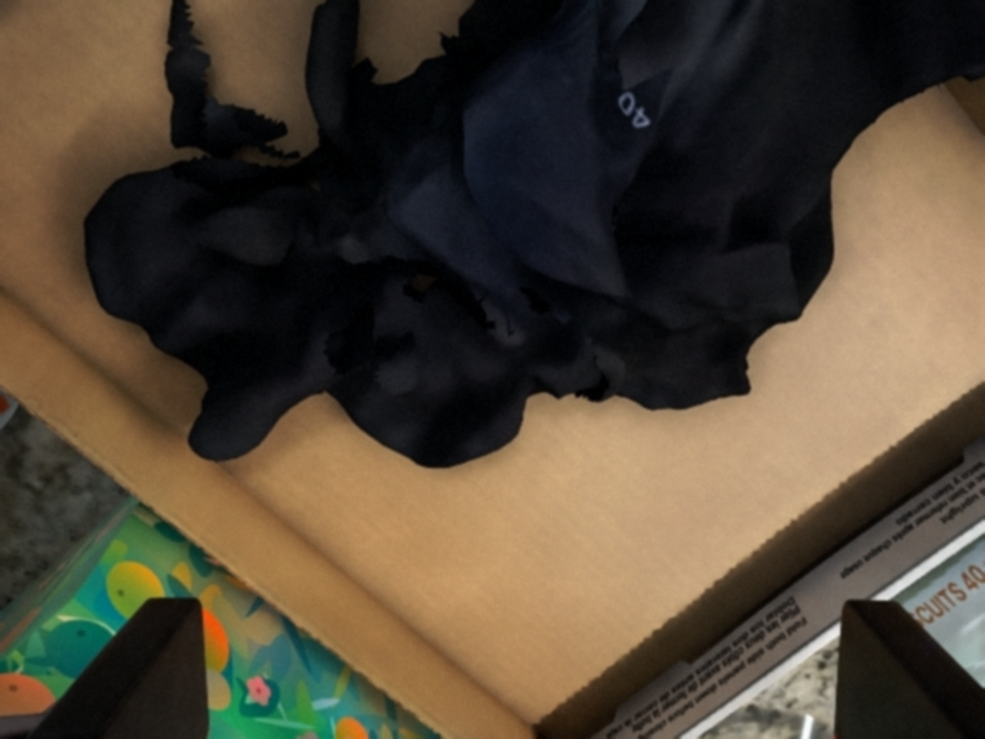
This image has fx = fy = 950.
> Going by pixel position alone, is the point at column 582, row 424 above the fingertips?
Yes.
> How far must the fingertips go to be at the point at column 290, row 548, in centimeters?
27.9 cm.
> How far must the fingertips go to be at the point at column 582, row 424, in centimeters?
25.6 cm.
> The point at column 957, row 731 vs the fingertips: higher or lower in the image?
Lower.
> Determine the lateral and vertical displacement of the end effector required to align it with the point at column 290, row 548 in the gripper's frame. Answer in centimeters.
Left by 9.0 cm, down by 8.1 cm.
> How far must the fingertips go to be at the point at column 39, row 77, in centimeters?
30.0 cm.
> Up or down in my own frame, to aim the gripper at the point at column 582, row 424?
Down.
